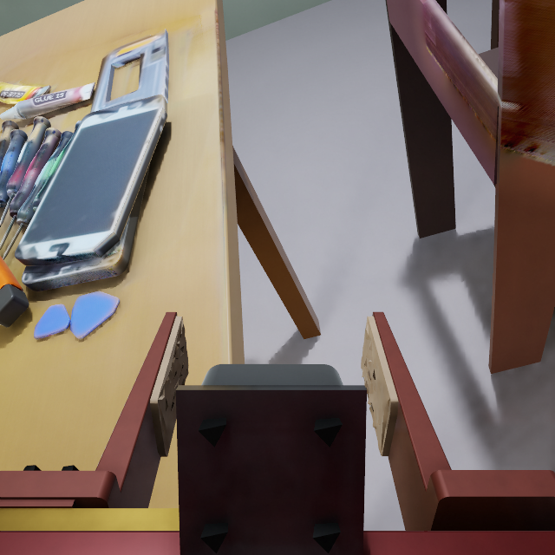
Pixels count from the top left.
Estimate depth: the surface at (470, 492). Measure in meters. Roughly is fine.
about 0.09 m

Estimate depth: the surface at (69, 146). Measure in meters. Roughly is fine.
about 0.39 m

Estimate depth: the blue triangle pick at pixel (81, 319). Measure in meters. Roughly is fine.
about 0.30 m

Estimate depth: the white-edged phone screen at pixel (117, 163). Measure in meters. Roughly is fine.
about 0.35 m

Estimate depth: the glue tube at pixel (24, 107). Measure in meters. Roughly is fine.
about 0.48 m

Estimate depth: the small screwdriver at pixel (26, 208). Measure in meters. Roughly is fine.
about 0.37 m

